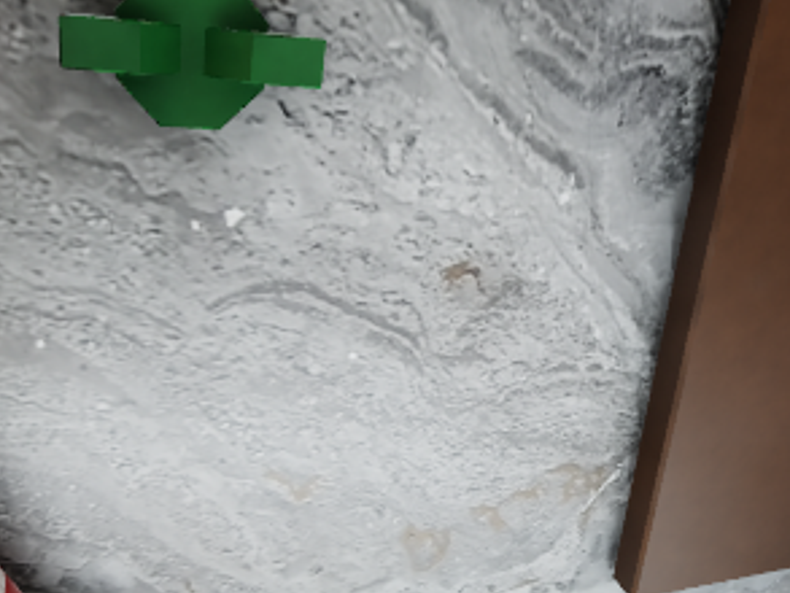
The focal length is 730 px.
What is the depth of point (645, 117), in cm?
15.4
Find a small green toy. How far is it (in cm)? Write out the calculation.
Position in the image: (211, 52)
Edge pixels: (59, 33), (323, 60)
Size in the image = √((323 - 59)² + (60 - 33)²) = 265 px
True size ≈ 3.8 cm
Distance = focal length × true size / size in the image = 730 × 3.8 / 265 = 10.5 cm
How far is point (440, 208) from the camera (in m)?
0.153
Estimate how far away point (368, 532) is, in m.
0.186
